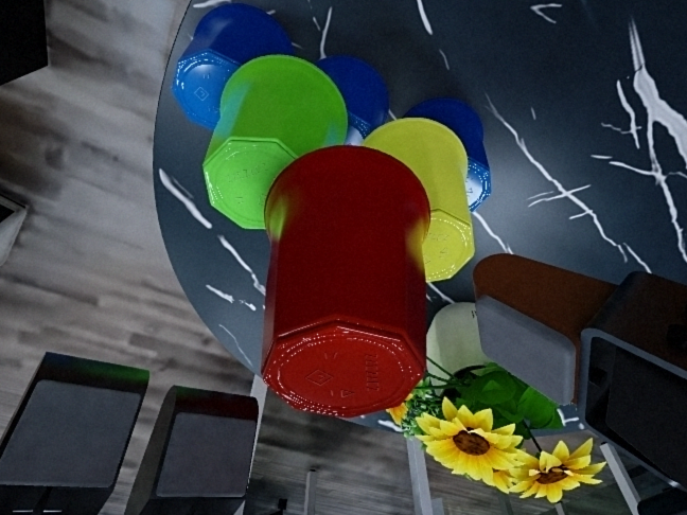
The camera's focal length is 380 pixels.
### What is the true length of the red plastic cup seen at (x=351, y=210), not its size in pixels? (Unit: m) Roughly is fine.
About 0.10 metres.

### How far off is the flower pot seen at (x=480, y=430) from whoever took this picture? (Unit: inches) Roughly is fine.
Around 12 inches.

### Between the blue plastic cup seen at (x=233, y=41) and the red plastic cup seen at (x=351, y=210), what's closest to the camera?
Pretty sure it's the red plastic cup.

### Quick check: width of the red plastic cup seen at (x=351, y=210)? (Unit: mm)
Something like 54 millimetres.

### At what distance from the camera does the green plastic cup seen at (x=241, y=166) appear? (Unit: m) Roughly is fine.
Maybe 0.16 metres.

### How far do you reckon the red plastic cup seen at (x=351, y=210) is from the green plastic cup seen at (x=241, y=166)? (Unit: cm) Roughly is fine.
About 6 centimetres, straight-line.

